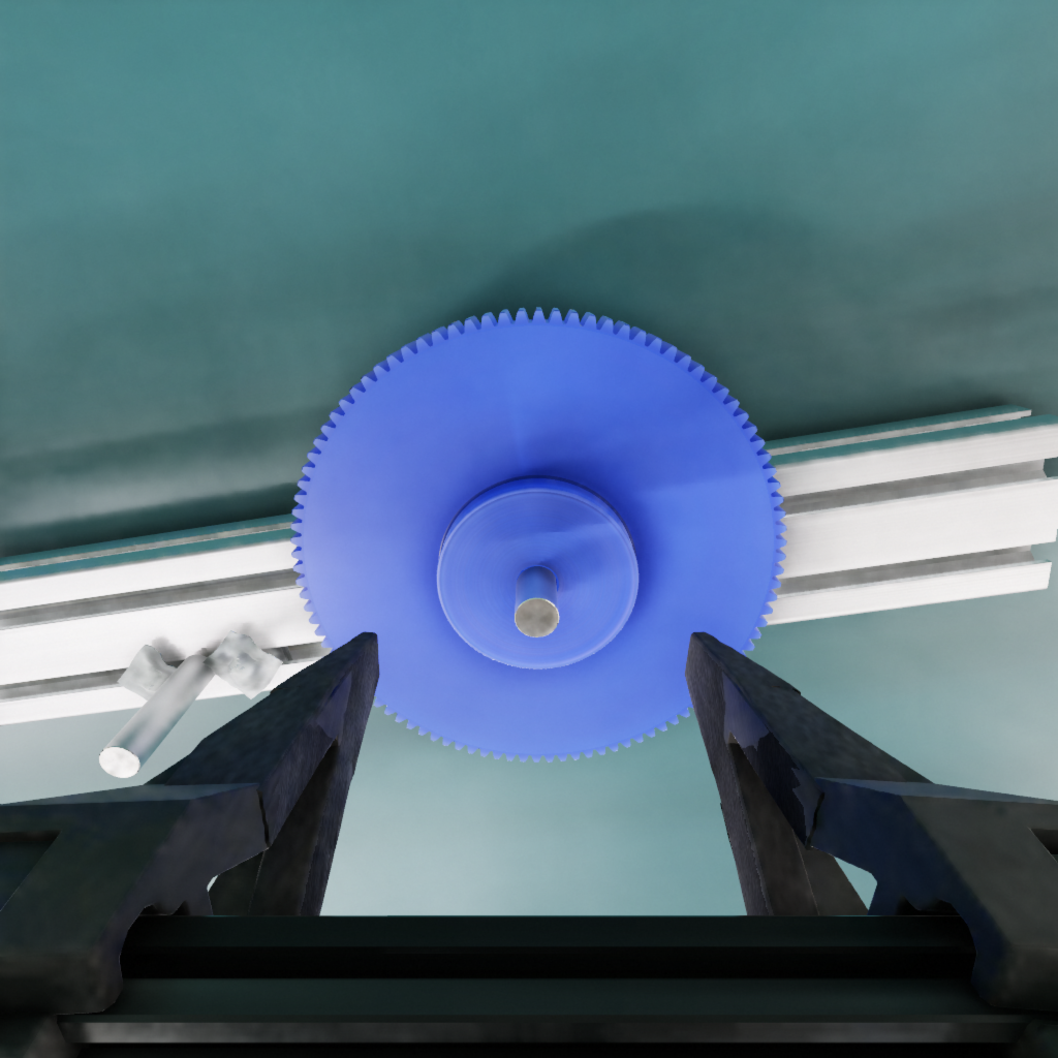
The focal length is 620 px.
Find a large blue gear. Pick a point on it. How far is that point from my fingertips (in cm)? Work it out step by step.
Where the fingertips would meet: pixel (533, 660), depth ≈ 15.0 cm
Large blue gear: pixel (680, 538), depth ≈ 18.7 cm
Forward = object depth - fingertip depth = 18.7 - 15.0 = 3.7 cm
Right of the fingertips ≈ 4.5 cm
Down from the fingertips ≈ -2.9 cm
Straight-line distance = √(forward² + right² + down²) = √(3.7² + 4.5² + (-2.9)²) = 6.5 cm
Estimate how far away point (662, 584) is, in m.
0.193
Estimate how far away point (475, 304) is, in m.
0.211
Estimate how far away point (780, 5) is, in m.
0.179
